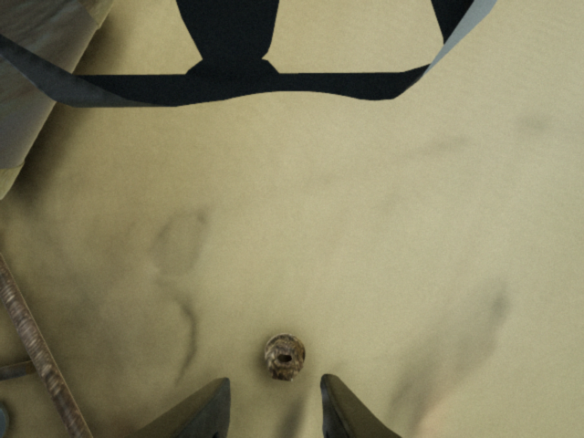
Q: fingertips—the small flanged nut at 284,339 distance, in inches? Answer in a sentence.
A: The gap from the gripper tips to the small flanged nut at 284,339 is around 0.7 in.
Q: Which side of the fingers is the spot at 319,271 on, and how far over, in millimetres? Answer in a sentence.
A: Measured sideways from the fingers, the position of the spot at 319,271 is 16 mm to the right.
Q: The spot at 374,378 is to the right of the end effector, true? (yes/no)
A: yes
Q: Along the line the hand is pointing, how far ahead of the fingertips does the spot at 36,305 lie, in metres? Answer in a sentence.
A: The along-axis distance from the fingertips to the spot at 36,305 works out to 0.016 m.
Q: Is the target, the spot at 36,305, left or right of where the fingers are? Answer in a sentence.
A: With the gripper as reference, the spot at 36,305 sits to the left.
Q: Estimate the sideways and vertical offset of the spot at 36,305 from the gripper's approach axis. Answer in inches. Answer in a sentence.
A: To center the spot at 36,305 on the tool axis, the gripper moves 3.6 in to the left and 0.9 in up.
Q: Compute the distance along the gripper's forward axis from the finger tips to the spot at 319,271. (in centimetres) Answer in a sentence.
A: The axial distance from the jaws to the spot at 319,271 is 1.6 cm.
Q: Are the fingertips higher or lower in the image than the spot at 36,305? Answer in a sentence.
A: The fingertips are lower in the image.
